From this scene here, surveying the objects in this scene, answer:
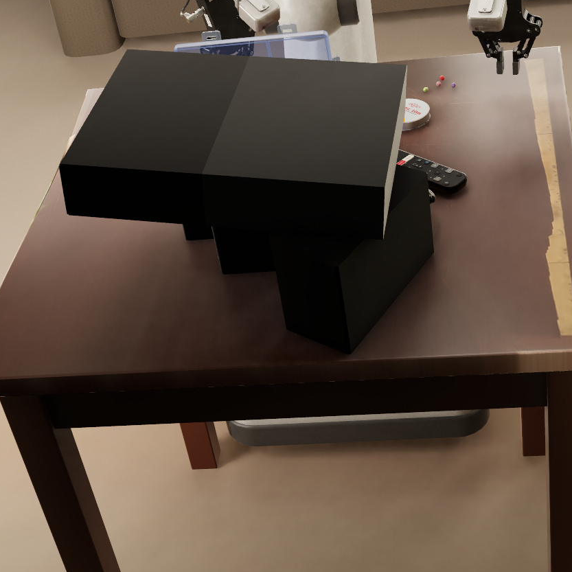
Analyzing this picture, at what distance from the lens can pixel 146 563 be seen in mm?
2050

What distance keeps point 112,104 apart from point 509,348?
0.506 meters

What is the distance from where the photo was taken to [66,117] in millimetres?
3434

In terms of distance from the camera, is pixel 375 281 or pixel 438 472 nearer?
pixel 375 281

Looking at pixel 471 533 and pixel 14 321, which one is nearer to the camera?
pixel 14 321

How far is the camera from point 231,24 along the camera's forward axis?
64.42 inches

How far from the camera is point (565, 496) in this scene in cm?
135.6

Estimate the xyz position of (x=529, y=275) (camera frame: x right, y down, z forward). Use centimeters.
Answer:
(26.8, -1.1, 129.2)

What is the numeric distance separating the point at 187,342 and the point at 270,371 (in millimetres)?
106

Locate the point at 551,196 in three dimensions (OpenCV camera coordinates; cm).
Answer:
(31.8, -10.8, 140.7)

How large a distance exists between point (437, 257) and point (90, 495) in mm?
533

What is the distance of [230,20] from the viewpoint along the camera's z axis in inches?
64.26

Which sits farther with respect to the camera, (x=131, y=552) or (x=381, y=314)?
(x=131, y=552)

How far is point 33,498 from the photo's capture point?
2215 millimetres

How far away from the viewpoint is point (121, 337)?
1.309 meters

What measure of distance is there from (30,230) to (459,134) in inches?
22.67

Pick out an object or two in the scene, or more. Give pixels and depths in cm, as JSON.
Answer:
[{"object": "black rectangular box", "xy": [369, 278], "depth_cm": 122.6}]

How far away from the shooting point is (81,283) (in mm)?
1404
